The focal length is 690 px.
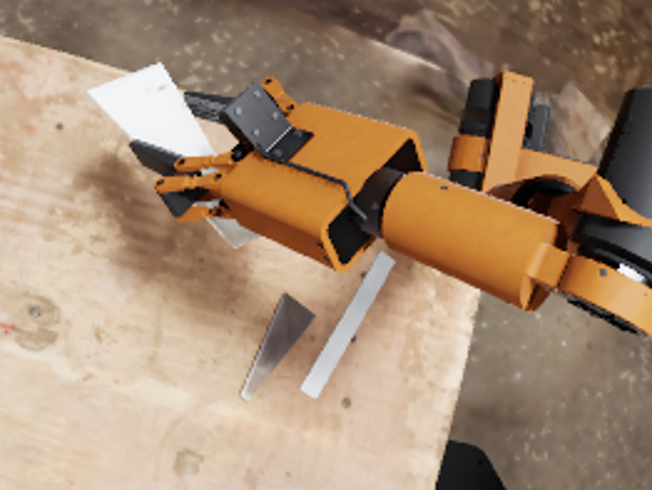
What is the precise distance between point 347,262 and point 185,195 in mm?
124

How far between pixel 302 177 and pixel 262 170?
28 millimetres

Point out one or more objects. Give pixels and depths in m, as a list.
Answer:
- dark wedge [287, 334]: 0.728 m
- narrow white offcut strip [354, 314]: 0.767 m

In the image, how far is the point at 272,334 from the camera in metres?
0.72

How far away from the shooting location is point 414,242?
0.33 meters

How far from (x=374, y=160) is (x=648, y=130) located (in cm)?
14.3

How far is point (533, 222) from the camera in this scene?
296mm

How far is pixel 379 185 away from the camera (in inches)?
13.68

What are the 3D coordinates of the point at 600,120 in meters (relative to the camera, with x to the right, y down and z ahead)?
(0.855, -0.400, 2.017)

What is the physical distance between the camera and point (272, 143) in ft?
1.28

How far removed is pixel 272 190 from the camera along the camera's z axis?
368 millimetres

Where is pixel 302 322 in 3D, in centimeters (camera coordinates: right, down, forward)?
(-2.5, 8.3, 73.6)

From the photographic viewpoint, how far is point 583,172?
0.54m

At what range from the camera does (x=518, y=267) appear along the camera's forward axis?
0.952 feet
